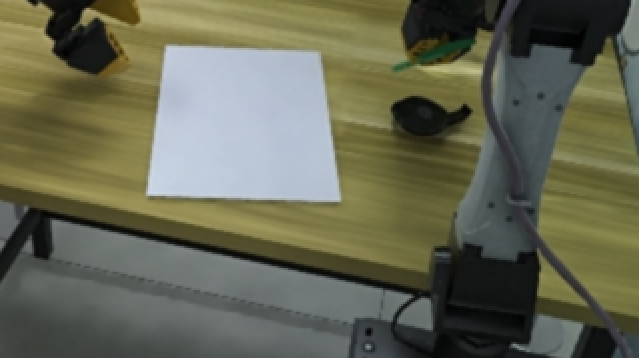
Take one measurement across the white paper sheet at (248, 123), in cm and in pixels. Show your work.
Actual span: about 21.3 cm
Opposite edges: (156, 121), (330, 126)
Apparent span = sqrt((330 - 156)^2 + (126 - 121)^2) = 174 px
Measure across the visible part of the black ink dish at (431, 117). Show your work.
Actual span: about 8.5 cm
Opposite edges: (390, 111), (457, 123)
Apparent span = sqrt((457 - 390)^2 + (123 - 111)^2) = 68 px
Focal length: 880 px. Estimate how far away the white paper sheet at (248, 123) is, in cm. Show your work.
Depth = focal length * actual span / apparent span = 880 * 21.3 / 174 = 107.7 cm
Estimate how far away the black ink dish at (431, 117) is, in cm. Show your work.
Depth = focal length * actual span / apparent span = 880 * 8.5 / 68 = 110.0 cm
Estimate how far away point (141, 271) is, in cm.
184.4
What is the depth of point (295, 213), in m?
0.965
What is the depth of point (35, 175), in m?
0.980
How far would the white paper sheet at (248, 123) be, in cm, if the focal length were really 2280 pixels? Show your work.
Depth = focal length * actual span / apparent span = 2280 * 21.3 / 174 = 279.1 cm
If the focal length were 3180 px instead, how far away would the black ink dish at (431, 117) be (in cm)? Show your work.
Depth = focal length * actual span / apparent span = 3180 * 8.5 / 68 = 397.5 cm
